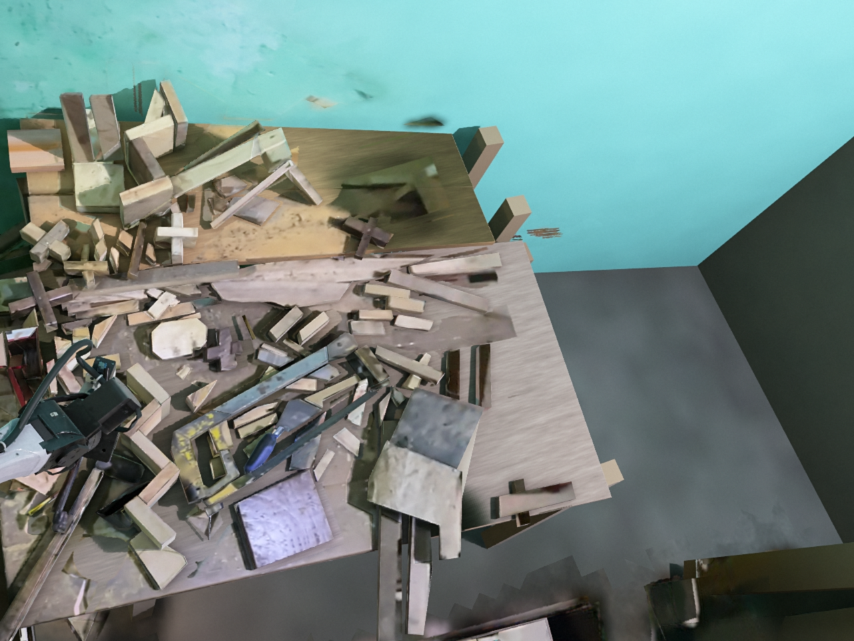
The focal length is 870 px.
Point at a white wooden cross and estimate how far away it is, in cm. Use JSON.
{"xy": [175, 242], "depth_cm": 151.6}
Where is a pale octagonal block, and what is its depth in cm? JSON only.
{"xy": [177, 334], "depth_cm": 153.0}
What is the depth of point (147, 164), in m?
1.49
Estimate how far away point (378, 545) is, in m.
1.53
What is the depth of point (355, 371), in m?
1.63
